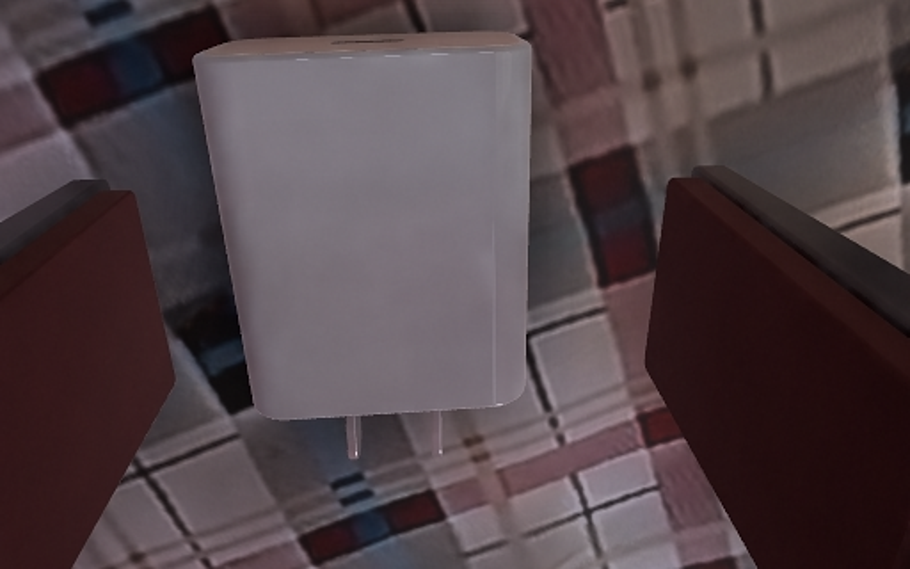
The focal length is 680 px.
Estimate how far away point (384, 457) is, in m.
0.12
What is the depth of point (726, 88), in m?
0.10
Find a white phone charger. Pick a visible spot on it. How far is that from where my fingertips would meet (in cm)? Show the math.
Where the fingertips would meet: pixel (409, 284), depth ~ 7.5 cm
White phone charger: pixel (342, 160), depth ~ 7.6 cm
Forward = object depth - fingertip depth = 7.6 - 7.5 = 0.1 cm
Right of the fingertips ~ -0.8 cm
Down from the fingertips ~ -1.4 cm
Total distance = sqrt(forward**2 + right**2 + down**2) = sqrt(0.1**2 + (-0.8)**2 + (-1.4)**2) = 1.6 cm
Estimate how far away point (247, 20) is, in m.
0.09
